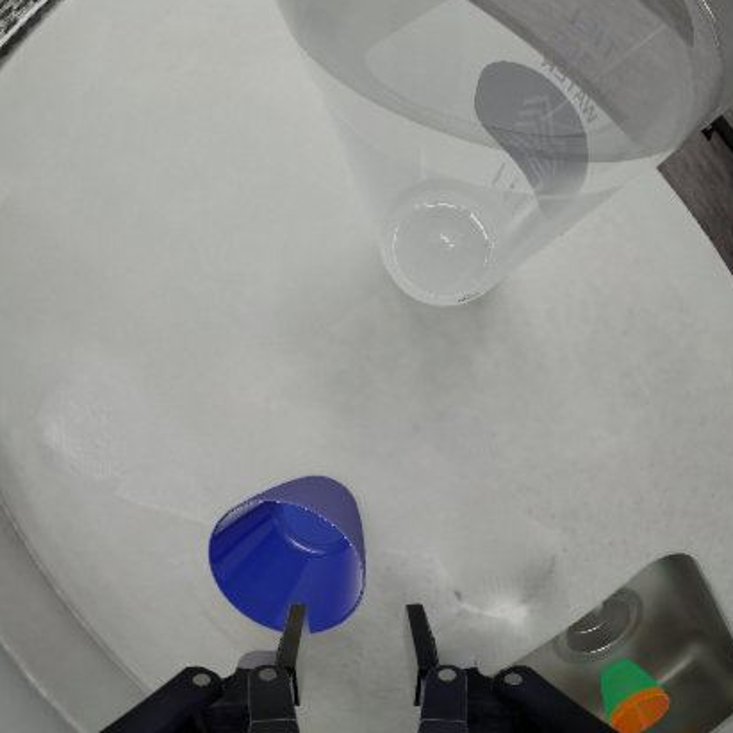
The camera sees the green cup seen at (616,691) at a depth of thirty-three centimetres.
The spot at pixel (150,619) and the green cup seen at (616,691) are fifty-two centimetres apart.
The camera sees the blue cup seen at (305,551) at a depth of twenty-four centimetres.
The spot at pixel (386,441) is at a depth of twenty-five centimetres.
Seen from the camera, the spot at pixel (666,494) lies at a depth of twenty-three centimetres.
Seen from the camera, of the spot at pixel (500,375) and the spot at pixel (717,122) the further one is the spot at pixel (717,122).
The distance between the lens and the spot at pixel (82,535) is twenty-eight centimetres.
The spot at pixel (386,441) lies at a distance from the blue cup seen at (305,551) of about nine centimetres.
